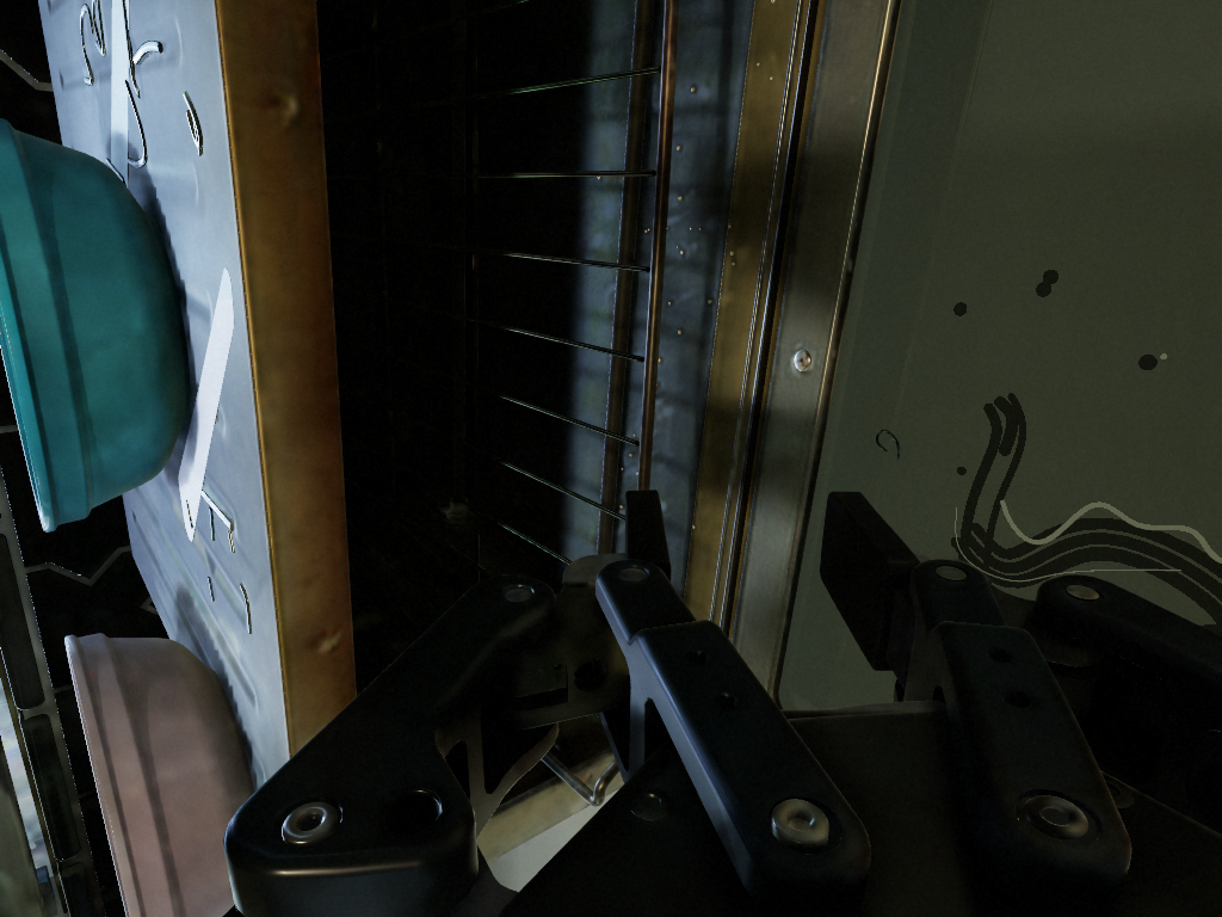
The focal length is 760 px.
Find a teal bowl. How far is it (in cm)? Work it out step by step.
Position in the image: (116, 432)
Opposite edges: (53, 142), (123, 492)
Size in the image = √((123 - 53)² + (492 - 142)²) = 357 px
Physical size ≈ 9.5 cm
Distance from the camera = focal length · physical size / size in the image = 760 · 9.5 / 357 = 20.2 cm
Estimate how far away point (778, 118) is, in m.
0.267
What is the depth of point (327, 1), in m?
0.406
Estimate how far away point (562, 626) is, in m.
0.120
